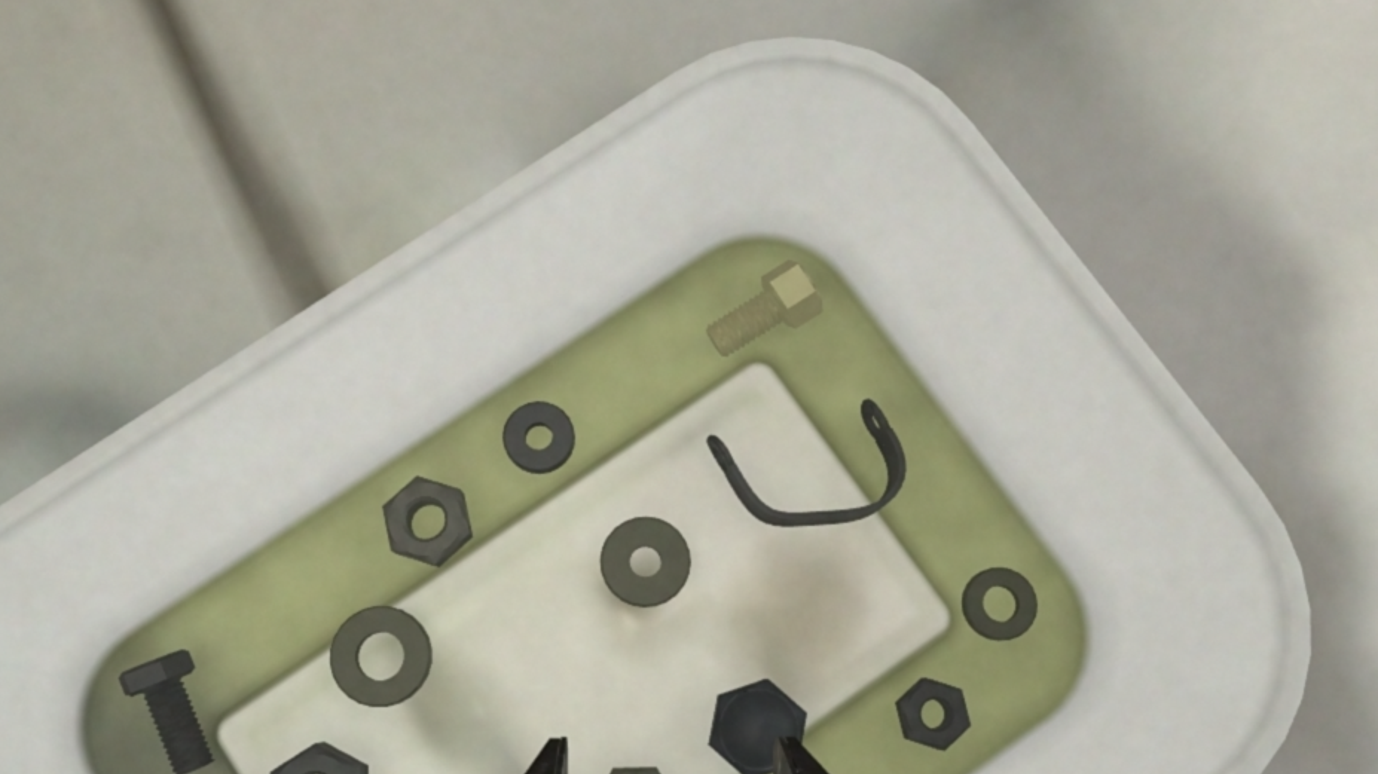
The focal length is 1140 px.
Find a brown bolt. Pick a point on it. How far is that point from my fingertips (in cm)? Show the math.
Where the fingertips would meet: at (671, 752), depth ≈ 13.3 cm
Brown bolt: at (793, 303), depth ≈ 20.1 cm
Ahead = object depth − fingertip depth = 20.1 − 13.3 = 6.8 cm
Right of the fingertips ≈ 2.4 cm
Down from the fingertips ≈ -6.5 cm
Distance = √(ahead² + right² + down²) = √(6.8² + 2.4² + (-6.5)²) = 9.7 cm
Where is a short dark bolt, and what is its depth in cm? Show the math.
Pixel: (180, 664)
Edge pixels: (151, 660), (196, 770)
Apparent size = √((196 − 151)² + (770 − 660)²) = 119 px
Physical size ≈ 2.0 cm
Depth = focal length × physical size ÷ apparent size = 1140 × 2.0 ÷ 119 = 19.2 cm
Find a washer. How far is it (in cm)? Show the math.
Pixel: (672, 568)
Edge pixels: (645, 516), (645, 607)
Apparent size = 607 − 516 = 91 px
Physical size ≈ 1.6 cm
Depth = focal length × physical size ÷ apparent size = 1140 × 1.6 ÷ 91 = 20.0 cm
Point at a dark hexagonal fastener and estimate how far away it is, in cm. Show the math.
Pixel: (752, 709)
Edge pixels: (724, 758), (783, 692)
Apparent size = √((783 − 724)² + (758 − 692)²) = 89 px
Physical size ≈ 1.5 cm
Depth = focal length × physical size ÷ apparent size = 1140 × 1.5 ÷ 89 = 19.2 cm
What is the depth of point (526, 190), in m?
0.166
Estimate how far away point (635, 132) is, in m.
0.170
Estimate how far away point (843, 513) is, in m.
0.194
